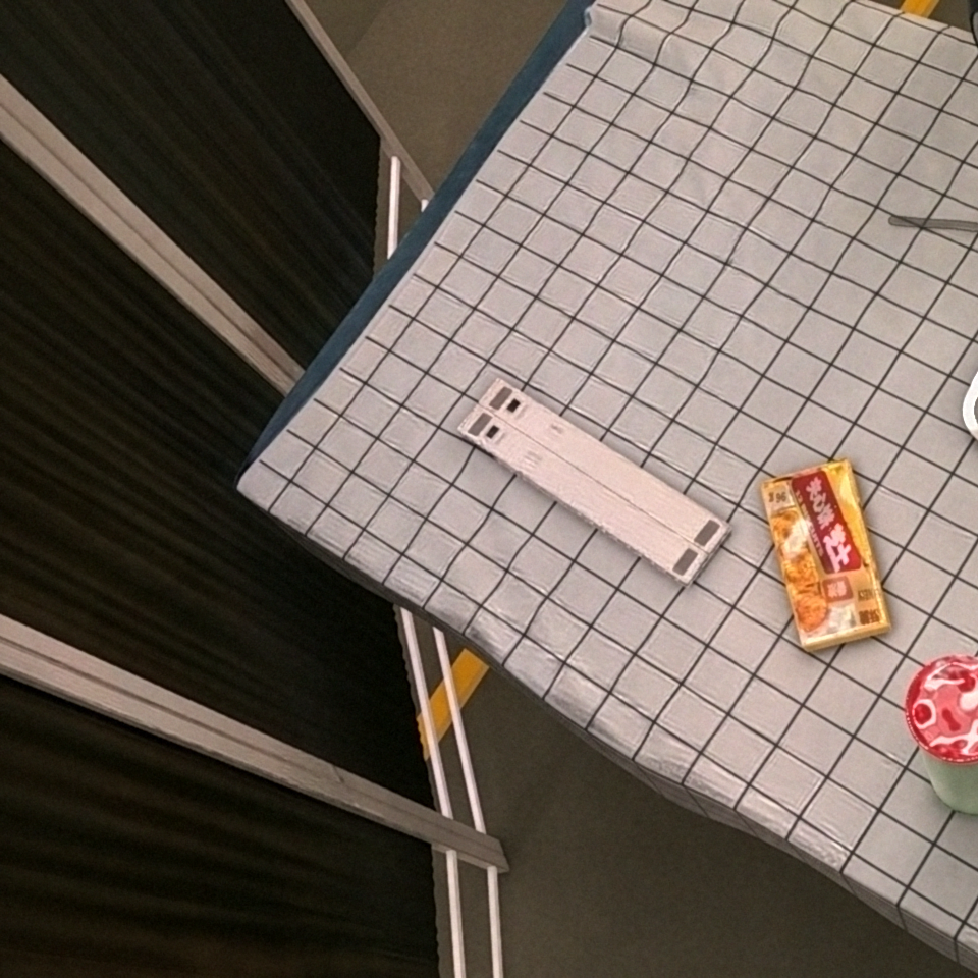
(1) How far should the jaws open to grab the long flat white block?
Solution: 0.06 m
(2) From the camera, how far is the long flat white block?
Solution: 1.27 m
